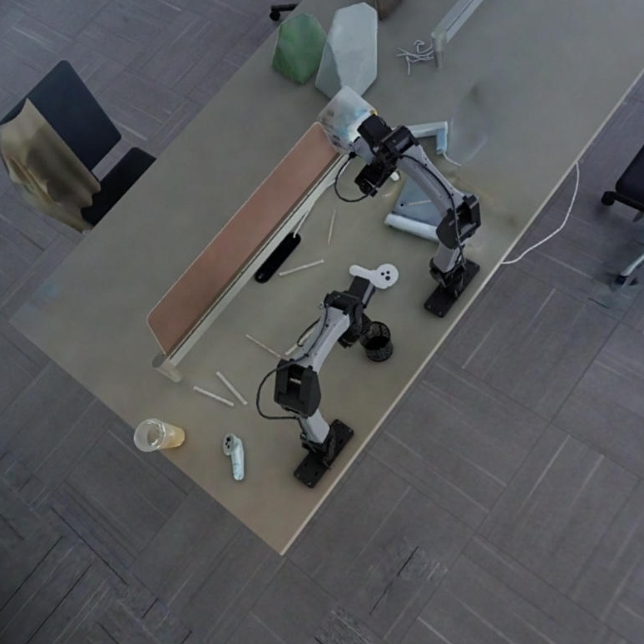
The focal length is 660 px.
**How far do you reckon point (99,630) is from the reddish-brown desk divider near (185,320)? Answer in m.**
1.41

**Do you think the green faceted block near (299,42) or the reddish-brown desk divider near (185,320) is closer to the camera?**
reddish-brown desk divider

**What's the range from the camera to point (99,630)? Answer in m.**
2.53

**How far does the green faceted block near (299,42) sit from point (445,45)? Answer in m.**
0.52

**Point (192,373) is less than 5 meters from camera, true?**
yes

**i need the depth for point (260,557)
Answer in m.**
2.51

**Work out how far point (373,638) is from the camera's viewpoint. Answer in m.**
2.31

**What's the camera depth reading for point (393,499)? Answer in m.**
2.50

